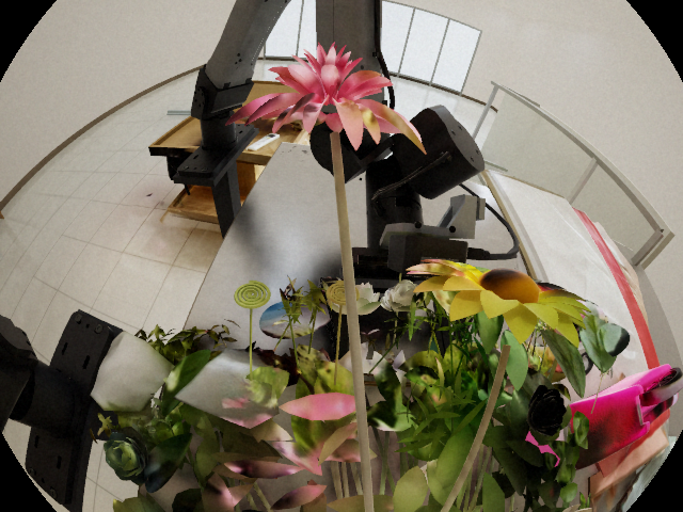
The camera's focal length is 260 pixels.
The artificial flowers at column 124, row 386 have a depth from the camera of 151 mm.
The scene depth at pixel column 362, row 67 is 187 mm.
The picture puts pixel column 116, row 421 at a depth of 179 mm.
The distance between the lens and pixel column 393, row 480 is 157 mm.
